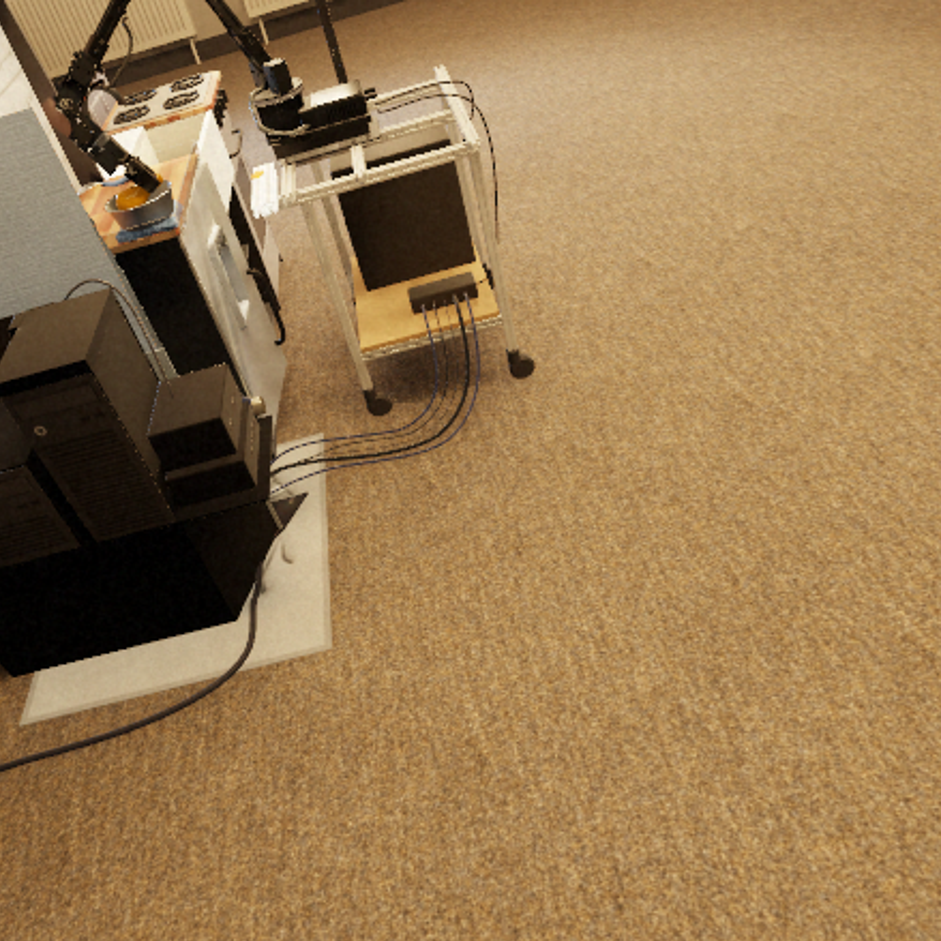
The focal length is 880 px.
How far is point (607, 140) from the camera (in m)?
2.659
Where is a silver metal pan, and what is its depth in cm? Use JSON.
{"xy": [142, 213], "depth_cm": 143.3}
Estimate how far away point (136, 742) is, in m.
1.353
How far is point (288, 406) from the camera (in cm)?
197.1
